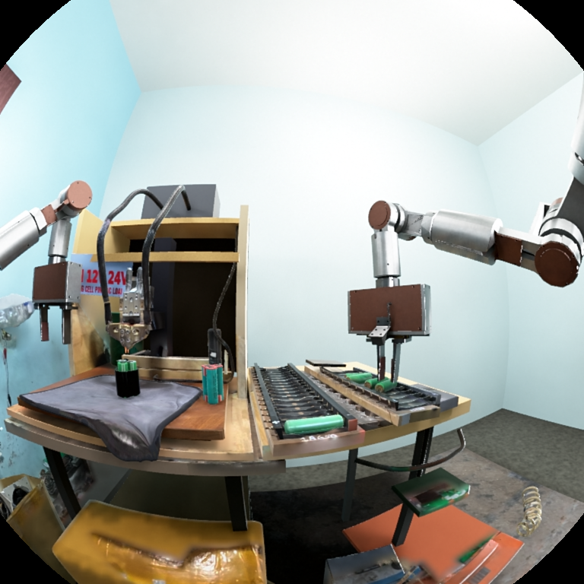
Is the black cell rack near [291, 385] nearer to the camera than the grey cloth mat near [118, 420], or the other way round? Reply in plain English.
That would be the grey cloth mat.
Is the surface at [335, 487] nearer to the camera than the surface at [218, 152], or the other way round? Reply in plain English.
That would be the surface at [335, 487].
Is the surface at [17, 296] nearer to the camera than the surface at [394, 27], or the other way round? Reply in plain English.
That would be the surface at [17, 296].
Is the surface at [46, 261] nearer to the camera than the surface at [368, 319], or the other way round? Reply in plain English.
That would be the surface at [368, 319].
Depth reading at the surface at [284, 35]? [mm] Reply in plain English.
Roughly 991 millimetres from the viewpoint.
how far is the grey cloth mat near [118, 420] from the surface at [46, 261] in real life
[mm] Reply in plain English.
Looks like 1056 millimetres.
What's the length of the vector from the surface at [284, 35] to the black cell rack near [291, 385]? [mm] Reply in plain English.
About 1859 millimetres, straight-line.
